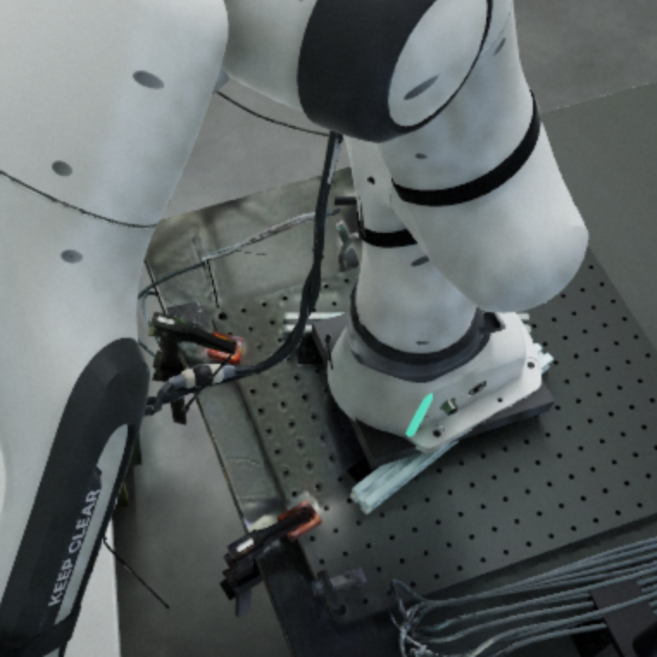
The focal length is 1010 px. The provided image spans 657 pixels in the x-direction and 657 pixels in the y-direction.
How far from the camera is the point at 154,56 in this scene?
39.4cm

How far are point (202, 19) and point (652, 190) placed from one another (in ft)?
3.304

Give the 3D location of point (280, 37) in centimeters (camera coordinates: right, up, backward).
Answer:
(-2.1, 12.6, -43.7)

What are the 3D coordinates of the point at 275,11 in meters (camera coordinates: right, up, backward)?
(-0.023, 0.136, -0.433)

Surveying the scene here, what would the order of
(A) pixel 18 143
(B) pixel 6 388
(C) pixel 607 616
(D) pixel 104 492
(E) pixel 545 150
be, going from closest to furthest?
(A) pixel 18 143 → (B) pixel 6 388 → (D) pixel 104 492 → (E) pixel 545 150 → (C) pixel 607 616

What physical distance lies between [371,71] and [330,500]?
26.74 inches

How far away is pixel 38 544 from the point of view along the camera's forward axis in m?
0.431

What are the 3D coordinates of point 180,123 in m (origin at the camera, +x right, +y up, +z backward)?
(-0.062, 0.086, -0.418)

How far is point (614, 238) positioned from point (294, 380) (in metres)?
0.444

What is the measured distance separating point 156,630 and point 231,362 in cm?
77.3

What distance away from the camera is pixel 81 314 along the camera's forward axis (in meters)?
0.421

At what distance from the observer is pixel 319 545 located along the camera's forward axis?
1014mm

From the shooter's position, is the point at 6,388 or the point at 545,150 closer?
the point at 6,388

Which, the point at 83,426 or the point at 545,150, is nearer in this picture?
the point at 83,426

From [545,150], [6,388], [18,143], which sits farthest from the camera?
[545,150]

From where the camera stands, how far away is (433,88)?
445 millimetres

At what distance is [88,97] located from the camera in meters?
0.389

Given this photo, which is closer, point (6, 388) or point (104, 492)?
point (6, 388)

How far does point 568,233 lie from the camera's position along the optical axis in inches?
28.02

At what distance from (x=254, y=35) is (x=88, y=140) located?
0.097 m

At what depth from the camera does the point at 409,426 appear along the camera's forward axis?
1013mm

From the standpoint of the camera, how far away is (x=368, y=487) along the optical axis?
1.025 meters

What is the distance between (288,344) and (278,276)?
49.0cm
